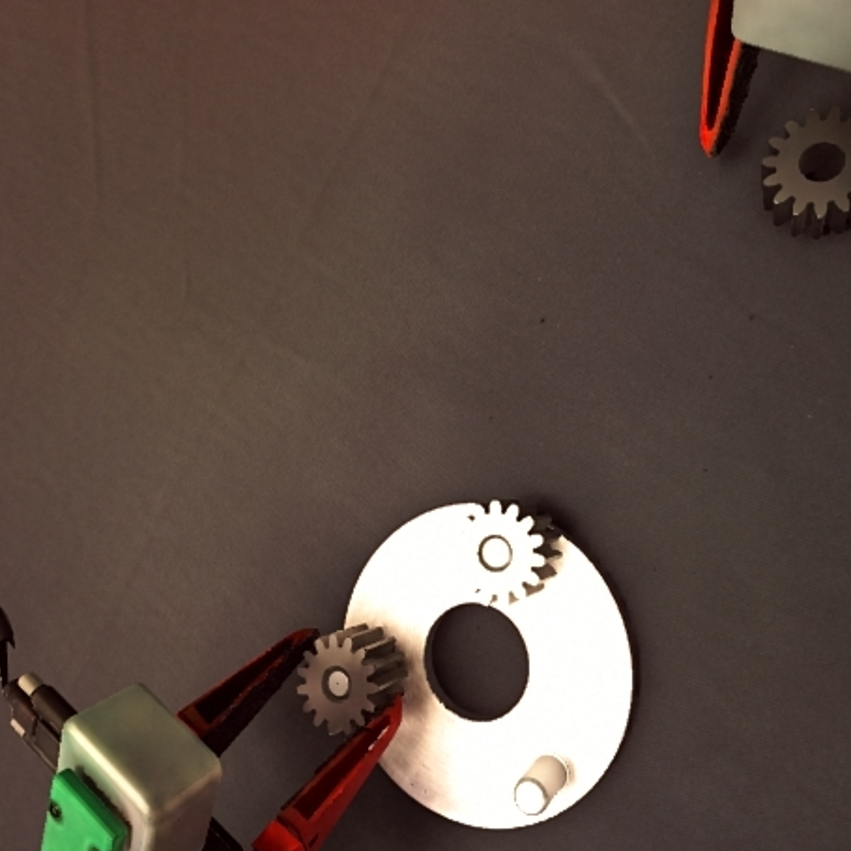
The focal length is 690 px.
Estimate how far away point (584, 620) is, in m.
0.288
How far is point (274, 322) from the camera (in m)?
0.371
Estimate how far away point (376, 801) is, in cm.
32.3
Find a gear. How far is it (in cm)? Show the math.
Location: (373, 679)
Endpoints: (321, 636), (375, 709)
Size in pixels = sqrt((375 - 321)^2 + (709 - 636)^2) = 91 px
Actual size: about 3.9 cm
Depth = focal length * actual size / size in pixels = 690 * 3.9 / 91 = 29.6 cm
